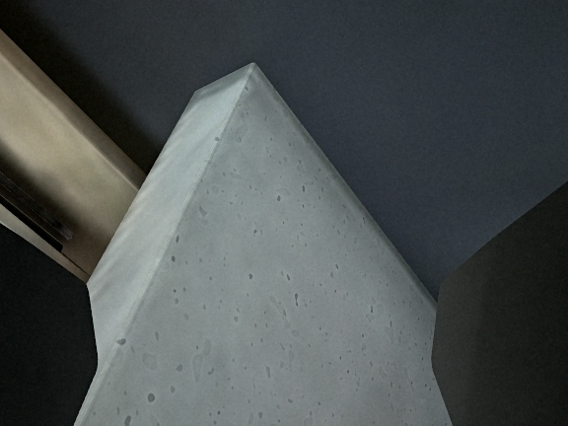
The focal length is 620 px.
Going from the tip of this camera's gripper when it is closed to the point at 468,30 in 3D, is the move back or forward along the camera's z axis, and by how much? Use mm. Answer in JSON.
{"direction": "forward", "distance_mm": 169}

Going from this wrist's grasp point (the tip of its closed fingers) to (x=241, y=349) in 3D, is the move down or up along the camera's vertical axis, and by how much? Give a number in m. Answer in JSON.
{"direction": "down", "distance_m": 0.037}

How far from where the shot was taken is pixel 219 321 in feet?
0.72

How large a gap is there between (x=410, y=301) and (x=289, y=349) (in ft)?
0.39

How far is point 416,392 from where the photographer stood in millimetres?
326

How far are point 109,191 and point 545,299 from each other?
0.941 feet

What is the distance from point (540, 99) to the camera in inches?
10.11

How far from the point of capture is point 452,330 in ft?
0.22

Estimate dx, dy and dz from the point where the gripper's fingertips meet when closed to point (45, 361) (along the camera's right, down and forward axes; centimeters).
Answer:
(-2.0, 0.1, -1.5)

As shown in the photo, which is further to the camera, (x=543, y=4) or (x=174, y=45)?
(x=174, y=45)

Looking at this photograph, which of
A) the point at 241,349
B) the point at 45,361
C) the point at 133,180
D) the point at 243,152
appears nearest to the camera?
the point at 45,361

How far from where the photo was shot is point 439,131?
0.924ft

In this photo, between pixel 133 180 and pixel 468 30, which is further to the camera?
pixel 133 180

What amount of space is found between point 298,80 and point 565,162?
0.12 metres

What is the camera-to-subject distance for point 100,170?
0.30m

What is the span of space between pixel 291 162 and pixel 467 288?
0.23m

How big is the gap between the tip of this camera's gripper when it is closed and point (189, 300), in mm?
143

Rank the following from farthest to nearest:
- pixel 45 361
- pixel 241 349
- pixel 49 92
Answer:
pixel 49 92 > pixel 241 349 > pixel 45 361

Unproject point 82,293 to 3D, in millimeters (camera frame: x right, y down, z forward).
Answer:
(-23, 9, 69)

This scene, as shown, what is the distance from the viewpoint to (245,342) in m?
0.23

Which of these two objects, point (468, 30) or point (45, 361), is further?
point (468, 30)

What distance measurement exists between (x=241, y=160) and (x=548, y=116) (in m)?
0.13

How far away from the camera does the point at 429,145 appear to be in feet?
0.95

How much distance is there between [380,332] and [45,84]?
0.644 ft

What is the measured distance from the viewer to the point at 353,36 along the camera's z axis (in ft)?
0.84

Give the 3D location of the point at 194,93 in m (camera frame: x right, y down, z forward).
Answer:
(-0.043, -0.058, 0.299)

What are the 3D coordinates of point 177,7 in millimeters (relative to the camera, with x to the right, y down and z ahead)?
(-46, -89, 269)
